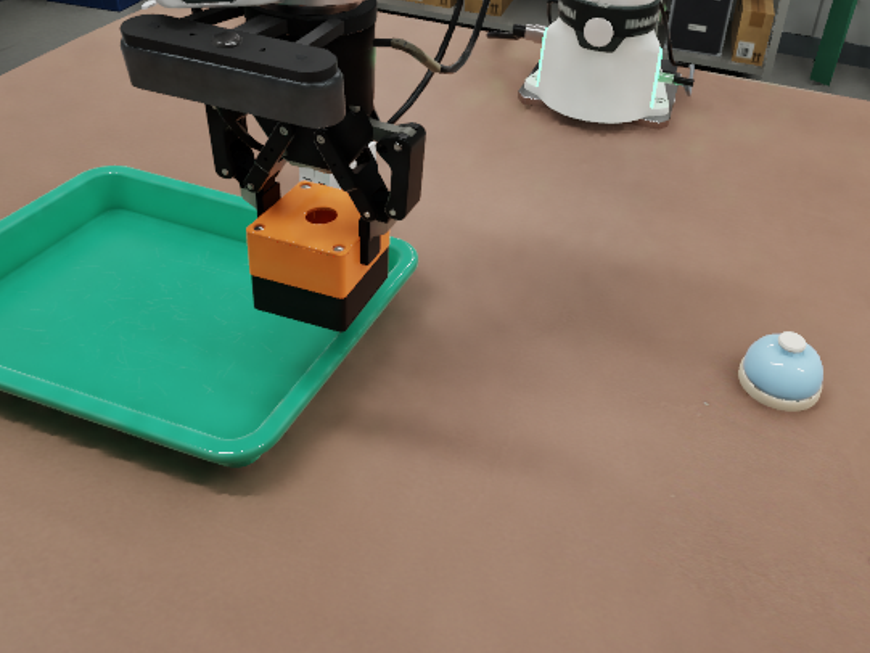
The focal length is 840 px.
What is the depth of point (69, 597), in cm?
46.8
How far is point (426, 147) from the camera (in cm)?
95.1
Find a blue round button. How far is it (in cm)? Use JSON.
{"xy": [798, 375], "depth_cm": 63.7}
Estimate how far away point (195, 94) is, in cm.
43.4
